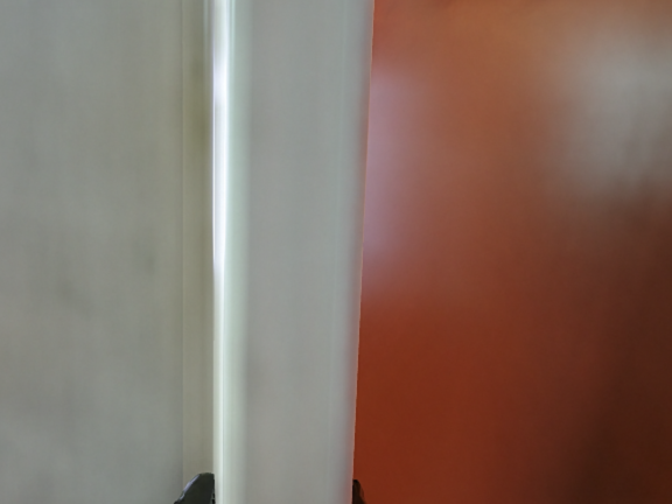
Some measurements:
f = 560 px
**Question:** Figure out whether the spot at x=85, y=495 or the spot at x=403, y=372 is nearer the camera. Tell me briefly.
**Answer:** The spot at x=85, y=495, it seems.

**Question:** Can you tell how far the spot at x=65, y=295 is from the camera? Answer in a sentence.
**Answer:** The camera is 9.7 centimeters from the spot at x=65, y=295.

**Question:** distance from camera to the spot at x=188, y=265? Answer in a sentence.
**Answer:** The depth is 9.6 centimeters.

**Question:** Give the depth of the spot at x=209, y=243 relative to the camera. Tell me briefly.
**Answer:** Estimated at 9.4 centimeters.

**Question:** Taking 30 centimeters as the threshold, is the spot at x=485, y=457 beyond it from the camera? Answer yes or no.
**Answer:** no

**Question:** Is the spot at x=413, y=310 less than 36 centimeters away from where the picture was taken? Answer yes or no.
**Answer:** yes

